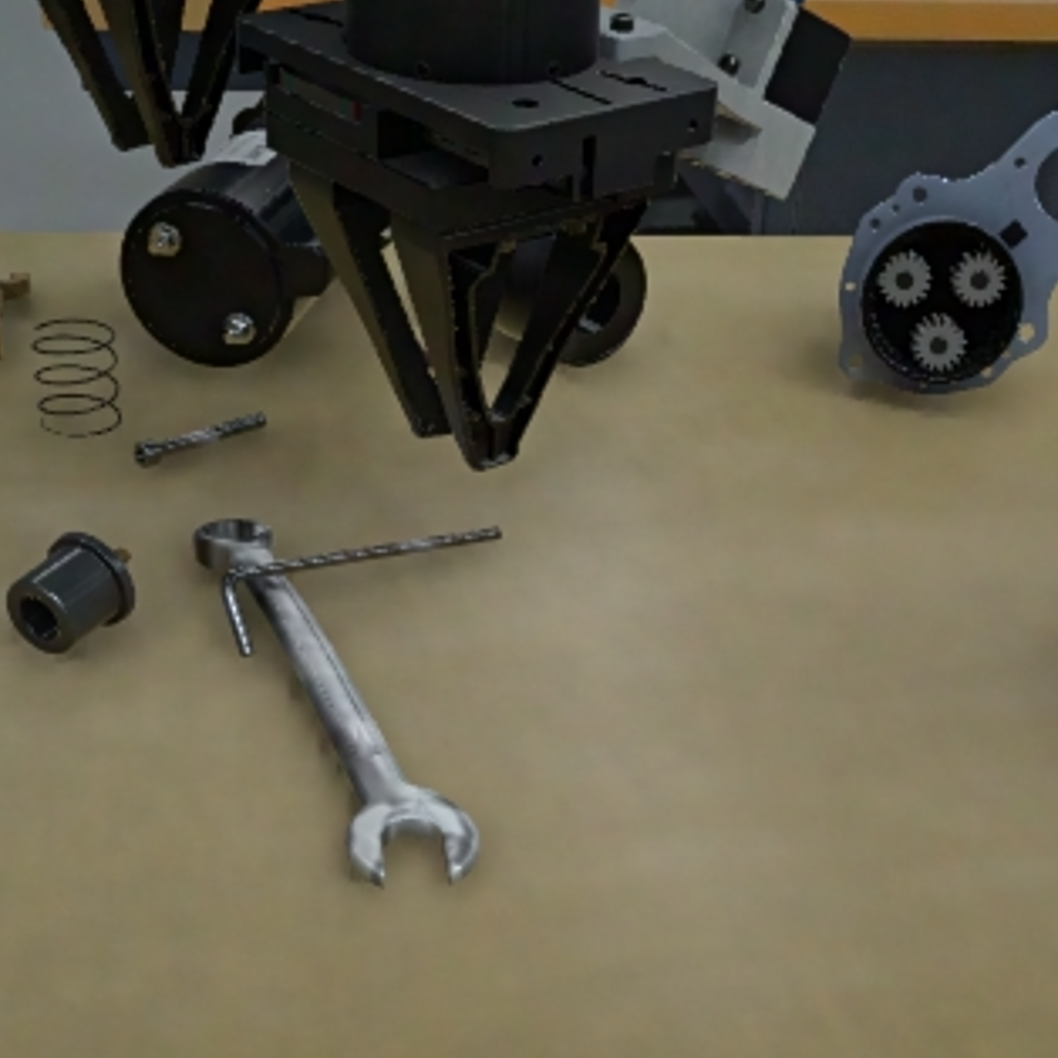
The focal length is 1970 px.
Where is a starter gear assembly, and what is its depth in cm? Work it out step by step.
Location: (941, 277)
Edge pixels: (921, 175), (1047, 326)
Span in the image = √((1047 − 921)² + (326 − 175)²) = 197 px
Physical span ≈ 7.0 cm
Depth = focal length × physical span / span in the image = 1970 × 7.0 / 197 = 70.0 cm
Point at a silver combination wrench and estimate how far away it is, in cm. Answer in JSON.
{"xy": [362, 742], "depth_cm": 49.0}
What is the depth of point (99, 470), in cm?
62.5
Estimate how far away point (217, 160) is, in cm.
69.6
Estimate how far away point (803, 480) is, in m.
0.65
